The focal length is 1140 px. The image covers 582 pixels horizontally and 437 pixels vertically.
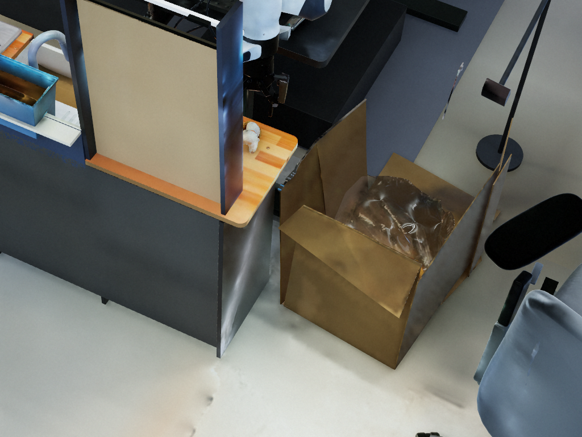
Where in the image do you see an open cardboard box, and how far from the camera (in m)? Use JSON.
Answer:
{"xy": [319, 287], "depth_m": 2.875}

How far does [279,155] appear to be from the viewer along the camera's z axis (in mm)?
2556

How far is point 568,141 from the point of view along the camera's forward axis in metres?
3.43

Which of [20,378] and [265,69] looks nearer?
[265,69]

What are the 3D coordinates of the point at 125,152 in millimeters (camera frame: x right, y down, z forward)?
(-361, -144, 2476)

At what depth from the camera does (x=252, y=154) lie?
2.55 metres

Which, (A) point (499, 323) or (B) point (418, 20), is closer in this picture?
(A) point (499, 323)

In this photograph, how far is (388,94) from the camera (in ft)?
11.48

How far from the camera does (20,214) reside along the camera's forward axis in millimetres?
2813

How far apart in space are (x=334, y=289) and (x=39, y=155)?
799mm

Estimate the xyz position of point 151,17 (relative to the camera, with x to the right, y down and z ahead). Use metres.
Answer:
(-0.328, -0.471, 2.667)

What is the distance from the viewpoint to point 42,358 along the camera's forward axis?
285.3cm

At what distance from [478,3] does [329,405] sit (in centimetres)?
161.2

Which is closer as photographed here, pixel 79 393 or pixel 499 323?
pixel 499 323

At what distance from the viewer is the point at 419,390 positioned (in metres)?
2.87

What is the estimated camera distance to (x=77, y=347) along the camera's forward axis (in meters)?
2.88

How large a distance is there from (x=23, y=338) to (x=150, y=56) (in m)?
1.01

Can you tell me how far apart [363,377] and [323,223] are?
430mm
